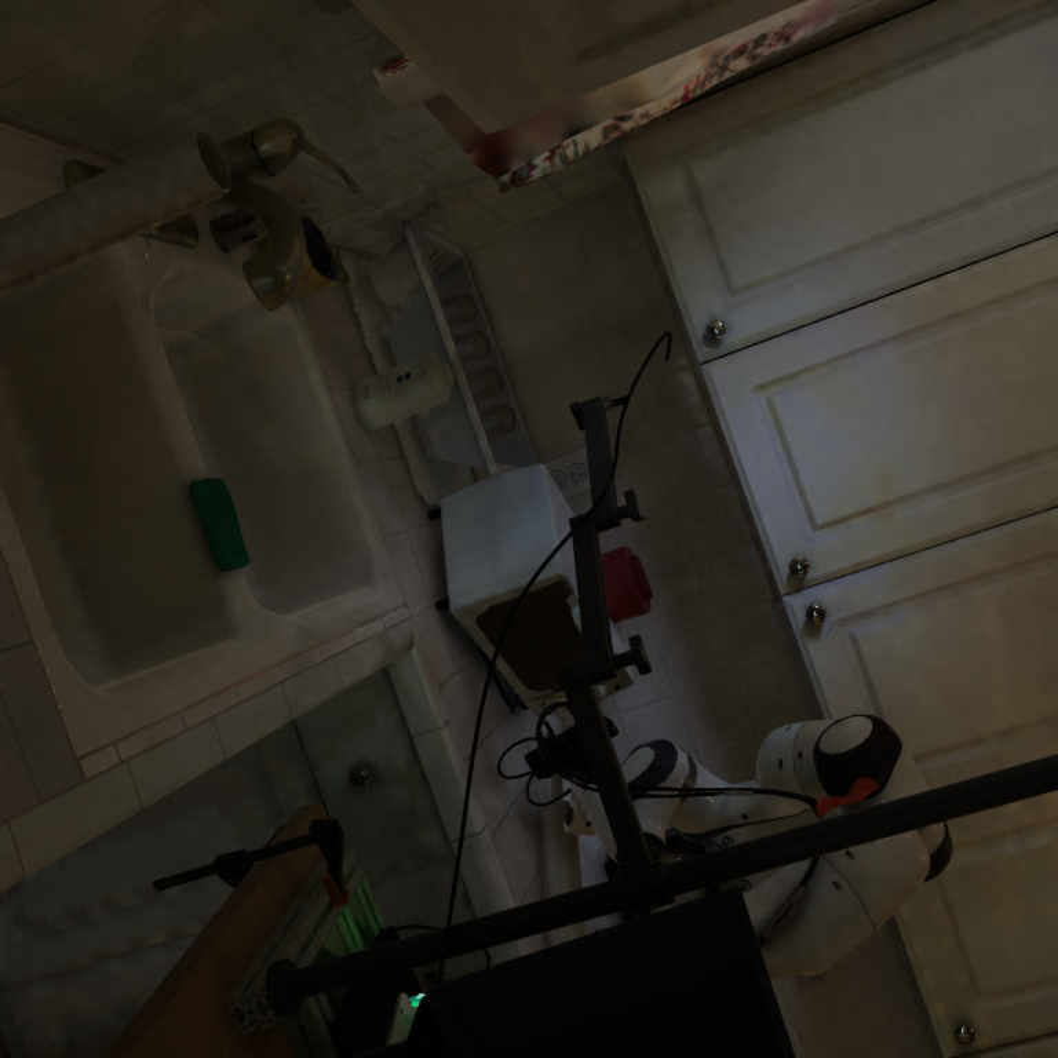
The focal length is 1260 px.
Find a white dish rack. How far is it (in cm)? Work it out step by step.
Position in the image: (422, 318)
Edge pixels: (401, 238), (483, 469)
Apparent span = √((483 - 401)² + (469 - 238)²) = 245 px
True span ≈ 39.3 cm
Distance from the camera = focal length · true span / apparent span = 1260 · 39.3 / 245 = 202.1 cm
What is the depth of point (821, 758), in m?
1.461
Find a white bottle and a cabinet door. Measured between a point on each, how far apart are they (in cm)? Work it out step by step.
White bottle: at (391, 387), depth ≈ 182.7 cm
Cabinet door: at (825, 493), depth ≈ 191.8 cm
Difference in the image plane ≈ 66.9 cm
Depth difference = 191.8 - 182.7 = 9.1 cm
Straight-line distance = √(difference in the image plane² + depth difference²) = √(66.9² + 9.1²) = 67.5 cm
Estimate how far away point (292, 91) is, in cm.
133.1
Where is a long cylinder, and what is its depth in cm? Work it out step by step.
Position in the image: (64, 230)
Edge pixels: (90, 177), (119, 242)
Apparent span = √((119 - 90)² + (242 - 177)²) = 71 px
True span ≈ 4.5 cm
Distance from the camera = focal length · true span / apparent span = 1260 · 4.5 / 71 = 79.9 cm
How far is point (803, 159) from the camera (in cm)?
188.1
